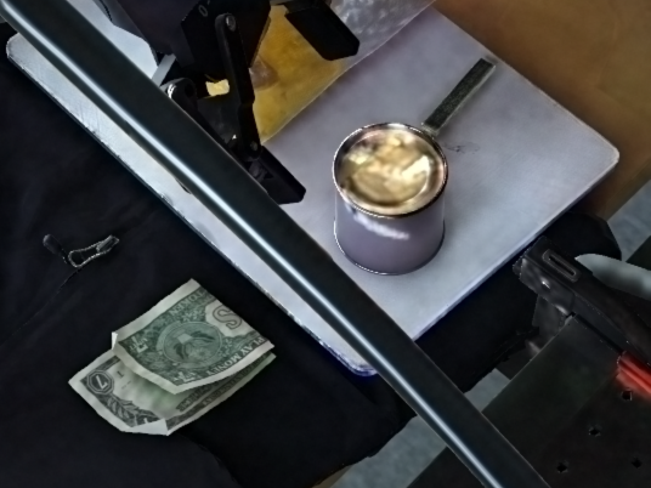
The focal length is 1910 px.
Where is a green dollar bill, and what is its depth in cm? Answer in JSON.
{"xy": [199, 358], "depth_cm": 96.8}
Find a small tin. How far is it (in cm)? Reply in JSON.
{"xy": [374, 220], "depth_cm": 95.6}
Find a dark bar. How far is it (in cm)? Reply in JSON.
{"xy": [452, 101], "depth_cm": 105.2}
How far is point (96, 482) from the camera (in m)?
0.94
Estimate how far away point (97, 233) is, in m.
1.02
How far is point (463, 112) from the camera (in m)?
1.05
